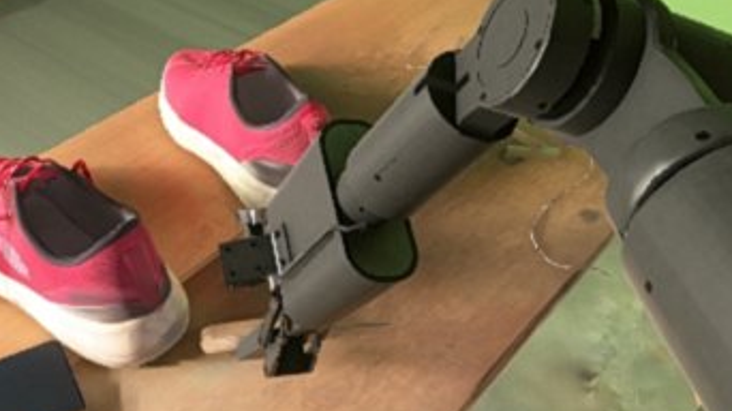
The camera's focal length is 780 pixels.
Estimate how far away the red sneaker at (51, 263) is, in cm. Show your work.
Real size ~ 11.6 cm
Endpoints: (22, 308), (100, 190)
Size in pixels = sqrt((100 - 22)**2 + (308 - 190)**2) = 141 px
Depth = focal length * real size / size in pixels = 780 * 11.6 / 141 = 64.2 cm
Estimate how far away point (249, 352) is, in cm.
56.3
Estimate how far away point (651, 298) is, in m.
0.225
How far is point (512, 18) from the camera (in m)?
0.307
